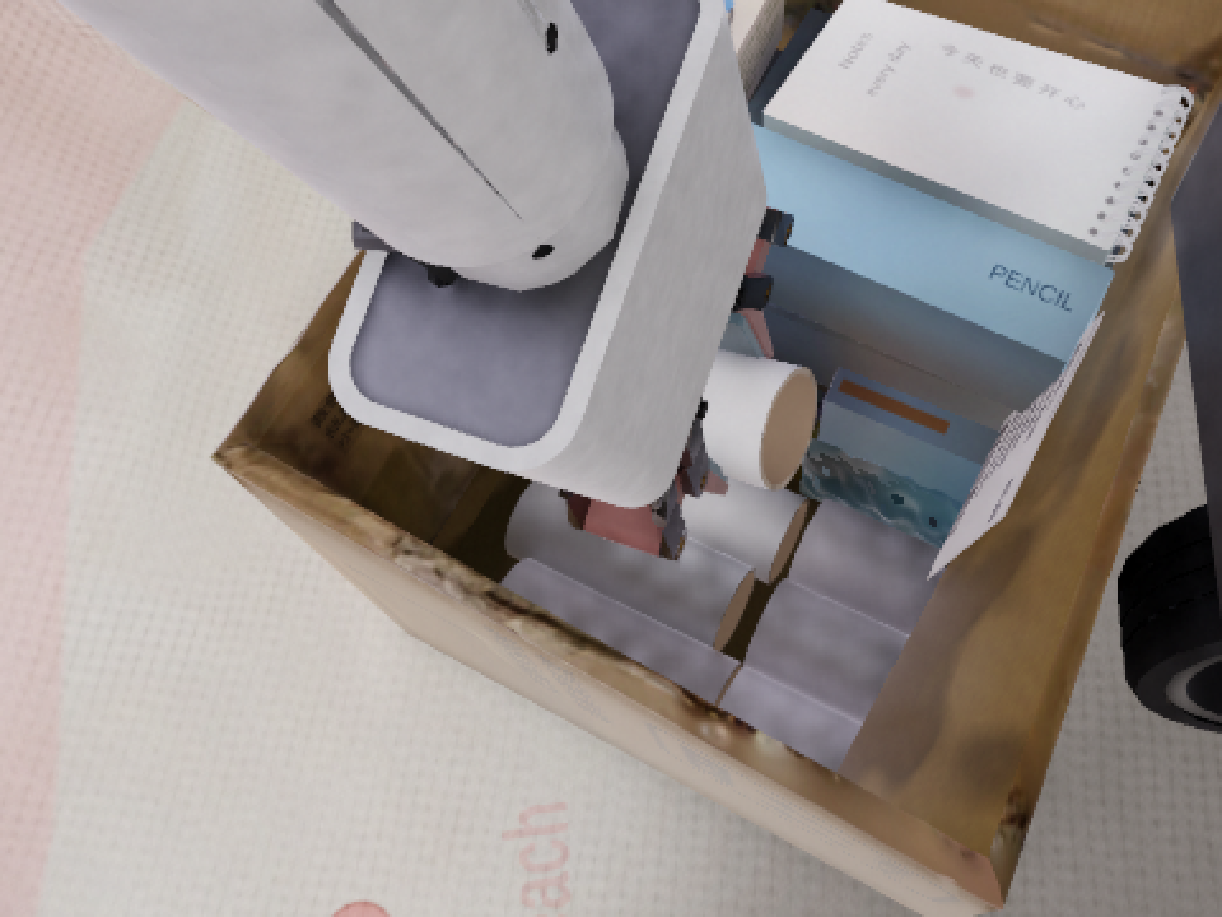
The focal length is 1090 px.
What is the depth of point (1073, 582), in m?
0.288
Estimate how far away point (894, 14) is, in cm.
42.9
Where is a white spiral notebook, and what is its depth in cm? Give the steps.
Position in the image: (1111, 131)
Endpoints: (815, 43), (1159, 183)
Apparent size = sqrt((1159 - 815)**2 + (183 - 43)**2) = 371 px
True size ~ 13.9 cm
Depth = focal length * true size / apparent size = 1090 * 13.9 / 371 = 40.8 cm
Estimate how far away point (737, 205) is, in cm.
21.9
